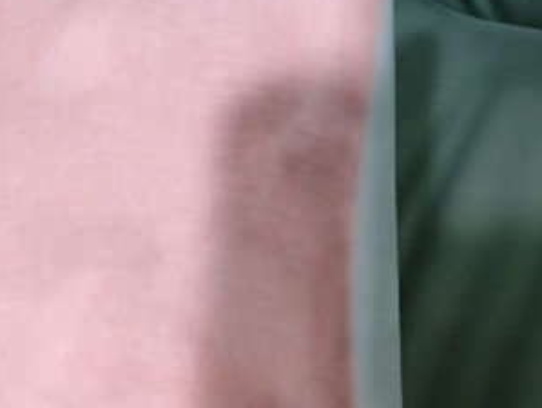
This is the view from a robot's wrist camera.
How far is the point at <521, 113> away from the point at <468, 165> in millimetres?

19 mm.

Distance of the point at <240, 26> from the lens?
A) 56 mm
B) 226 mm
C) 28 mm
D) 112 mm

D

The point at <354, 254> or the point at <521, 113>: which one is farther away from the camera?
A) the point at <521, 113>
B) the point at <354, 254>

A

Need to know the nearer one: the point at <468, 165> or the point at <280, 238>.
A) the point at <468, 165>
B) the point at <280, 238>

B

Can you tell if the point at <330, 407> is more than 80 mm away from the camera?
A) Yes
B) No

A

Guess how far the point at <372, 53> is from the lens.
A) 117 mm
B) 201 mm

A

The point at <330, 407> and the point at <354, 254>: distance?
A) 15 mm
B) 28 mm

A

